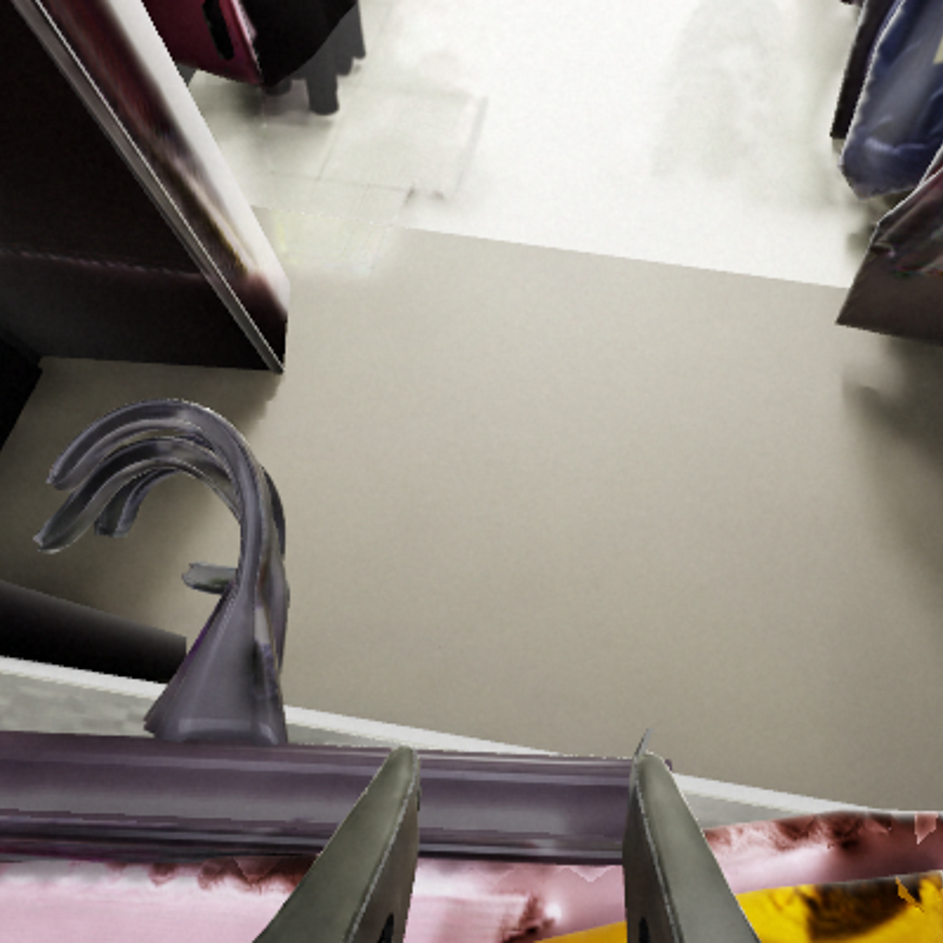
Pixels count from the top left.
Given the wrist camera frame, should the end effector be moved up or down to point directly at the dark clothes hanger at (272, 802)?
Answer: down
To aim the TCP right at the spot at pixel (20, 790), is that up or down in the image?
Answer: down
Which way is the dark clothes hanger at (272, 802) from the fingertips, left or right, and how far? Report lengths in millimeters.
Answer: 65 to the left
